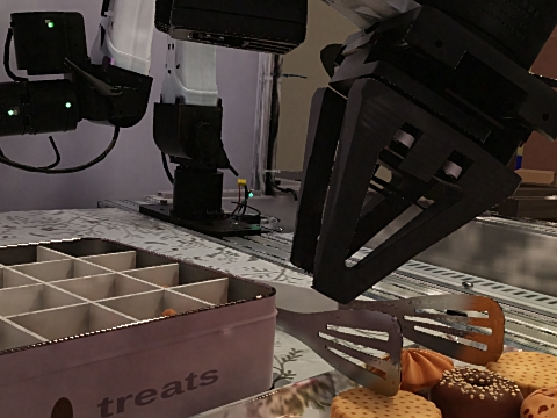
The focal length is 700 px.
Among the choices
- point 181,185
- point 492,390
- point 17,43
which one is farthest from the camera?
point 181,185

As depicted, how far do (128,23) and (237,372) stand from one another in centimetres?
54.3

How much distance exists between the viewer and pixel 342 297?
10.27 inches

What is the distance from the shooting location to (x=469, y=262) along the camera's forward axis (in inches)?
28.97

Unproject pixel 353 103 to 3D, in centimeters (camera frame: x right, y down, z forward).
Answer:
(2.6, -3.7, 24.4)

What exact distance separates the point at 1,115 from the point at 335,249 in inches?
22.21

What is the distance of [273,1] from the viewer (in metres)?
0.250

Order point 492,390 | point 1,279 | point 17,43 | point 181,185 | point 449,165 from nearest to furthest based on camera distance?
1. point 449,165
2. point 492,390
3. point 1,279
4. point 17,43
5. point 181,185

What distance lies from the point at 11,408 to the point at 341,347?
166mm

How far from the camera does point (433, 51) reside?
0.228 m

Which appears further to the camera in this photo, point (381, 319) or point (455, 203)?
point (381, 319)

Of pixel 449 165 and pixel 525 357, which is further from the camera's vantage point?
pixel 525 357

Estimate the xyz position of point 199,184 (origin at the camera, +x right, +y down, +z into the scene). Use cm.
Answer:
(-9.9, -3.1, 87.0)

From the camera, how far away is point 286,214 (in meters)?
1.002

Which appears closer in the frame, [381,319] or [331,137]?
[331,137]

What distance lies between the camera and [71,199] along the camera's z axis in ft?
3.372

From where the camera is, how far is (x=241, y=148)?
1.189 meters

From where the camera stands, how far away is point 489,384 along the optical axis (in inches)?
13.80

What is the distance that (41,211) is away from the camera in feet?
3.039

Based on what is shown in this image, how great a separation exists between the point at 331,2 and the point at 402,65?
0.049 m

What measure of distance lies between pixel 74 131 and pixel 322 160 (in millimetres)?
787

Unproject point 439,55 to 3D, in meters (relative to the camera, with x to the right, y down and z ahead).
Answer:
(0.052, -0.050, 0.228)
